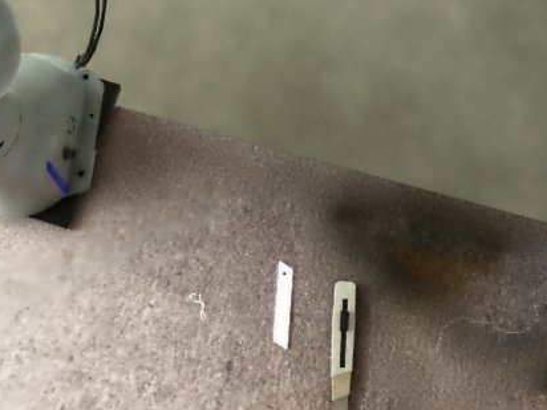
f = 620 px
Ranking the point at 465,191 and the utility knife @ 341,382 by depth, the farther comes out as the point at 465,191.
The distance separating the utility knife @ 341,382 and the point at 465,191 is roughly 1.0 m.
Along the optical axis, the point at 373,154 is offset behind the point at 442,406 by 0.9 m.
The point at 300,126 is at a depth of 1.7 m.
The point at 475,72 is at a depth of 1.7 m.
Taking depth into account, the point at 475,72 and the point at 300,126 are 0.5 m apart.
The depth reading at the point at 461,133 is 1.7 m.
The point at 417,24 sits 1.8 m from the camera.
